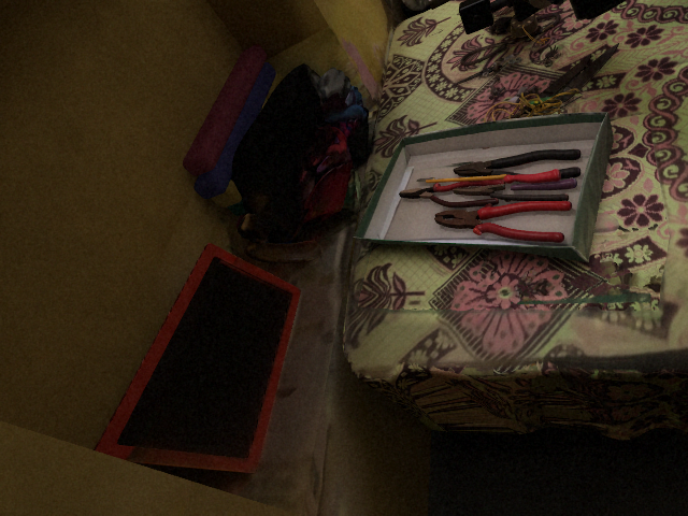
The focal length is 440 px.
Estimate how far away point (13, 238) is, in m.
0.556
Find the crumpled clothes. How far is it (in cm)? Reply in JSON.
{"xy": [353, 102], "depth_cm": 98.5}
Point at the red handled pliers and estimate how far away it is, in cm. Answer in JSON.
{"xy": [492, 212], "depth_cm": 68.0}
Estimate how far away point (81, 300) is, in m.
0.612
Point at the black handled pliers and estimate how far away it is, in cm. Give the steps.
Position in the image: (506, 162)
Edge pixels: (459, 175), (580, 152)
Size in pixels = sqrt((580 - 459)^2 + (175 - 152)^2) = 123 px
Physical size: about 19.1 cm
Depth = focal length * physical size / size in pixels = 440 * 19.1 / 123 = 68.3 cm
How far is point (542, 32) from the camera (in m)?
0.908
